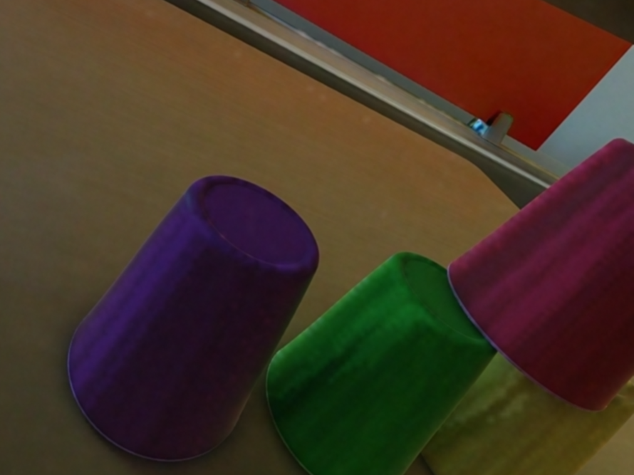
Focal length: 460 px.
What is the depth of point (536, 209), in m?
0.18
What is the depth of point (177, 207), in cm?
15.4
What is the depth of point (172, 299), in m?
0.14
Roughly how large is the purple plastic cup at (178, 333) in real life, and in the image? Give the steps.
True size ≈ 10.2 cm
Endpoints: (119, 446), (257, 185)
Size in the image = √((257 − 119)² + (446 − 185)²) = 295 px
